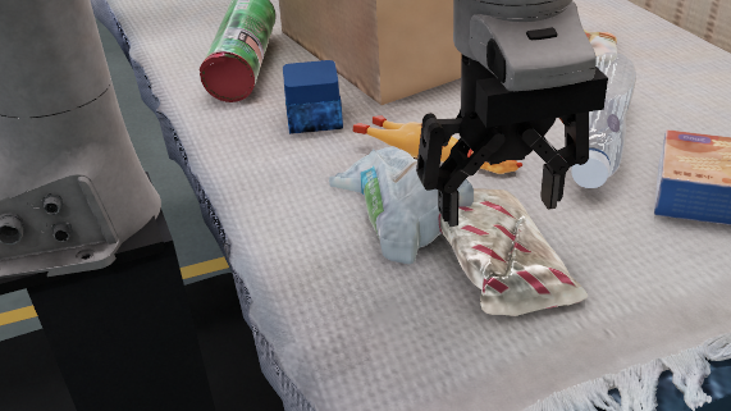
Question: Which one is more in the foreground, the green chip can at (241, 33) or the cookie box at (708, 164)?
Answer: The nearer to the camera, of the green chip can at (241, 33) and the cookie box at (708, 164), is the cookie box.

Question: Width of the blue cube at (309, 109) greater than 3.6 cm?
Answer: yes

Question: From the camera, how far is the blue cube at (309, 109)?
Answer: The range from the camera to the blue cube at (309, 109) is 92.6 cm.

